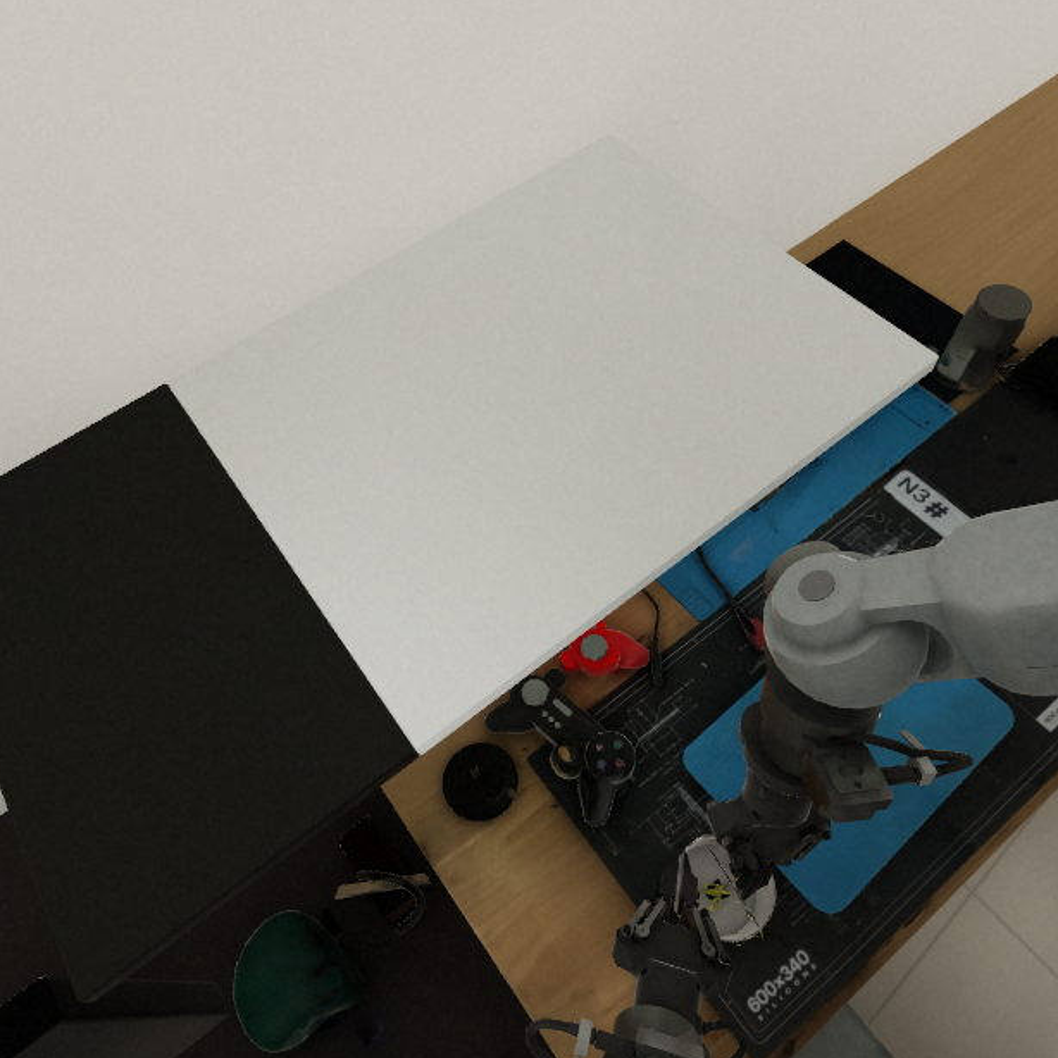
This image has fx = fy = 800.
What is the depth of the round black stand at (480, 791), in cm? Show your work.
True span: about 8.0 cm
Opposite edges: (480, 743), (480, 821)
Apparent span = 821 - 743 = 78 px
Depth = focal length * true span / apparent span = 800 * 8.0 / 78 = 82.1 cm
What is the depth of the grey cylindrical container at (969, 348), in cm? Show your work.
True span: about 6.6 cm
Opposite edges: (959, 321), (1007, 351)
Apparent span = sqrt((1007 - 959)^2 + (351 - 321)^2) = 57 px
Depth = focal length * true span / apparent span = 800 * 6.6 / 57 = 92.6 cm
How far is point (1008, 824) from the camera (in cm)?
78.6
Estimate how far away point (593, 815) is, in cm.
79.7
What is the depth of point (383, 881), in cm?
82.9
